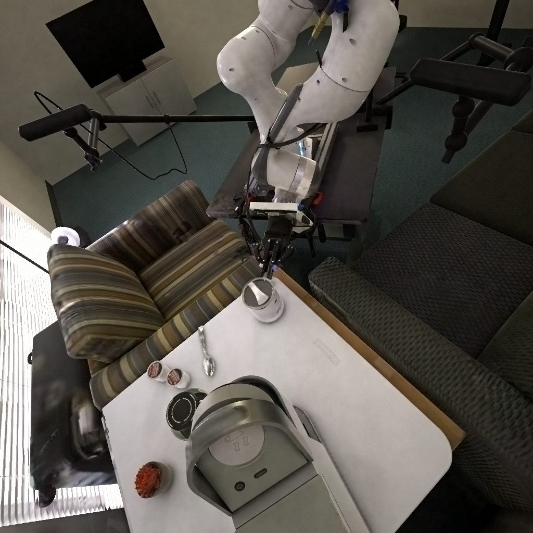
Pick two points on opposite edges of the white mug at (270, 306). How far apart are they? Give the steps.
Actual size ≈ 8.4 cm
Edges: (256, 317), (281, 299)
Apparent size = √((281 - 256)² + (317 - 299)²) = 31 px
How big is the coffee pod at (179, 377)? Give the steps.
Actual size ≈ 5.9 cm
Edges: (166, 376), (189, 378)
Apparent size = √((189 - 166)² + (378 - 376)²) = 23 px
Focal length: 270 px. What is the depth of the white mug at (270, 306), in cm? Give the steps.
Distance = focal length · actual size / apparent size = 270 · 8.4 / 31 = 73.2 cm
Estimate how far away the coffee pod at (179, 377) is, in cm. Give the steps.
Distance = focal length · actual size / apparent size = 270 · 5.9 / 23 = 69.3 cm
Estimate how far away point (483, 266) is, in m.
0.921
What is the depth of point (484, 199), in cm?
107.2
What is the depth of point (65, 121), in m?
0.652
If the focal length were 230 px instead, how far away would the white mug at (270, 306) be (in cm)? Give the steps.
Distance = focal length · actual size / apparent size = 230 · 8.4 / 31 = 62.3 cm
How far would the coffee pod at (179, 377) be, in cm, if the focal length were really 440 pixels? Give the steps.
Distance = focal length · actual size / apparent size = 440 · 5.9 / 23 = 112.9 cm
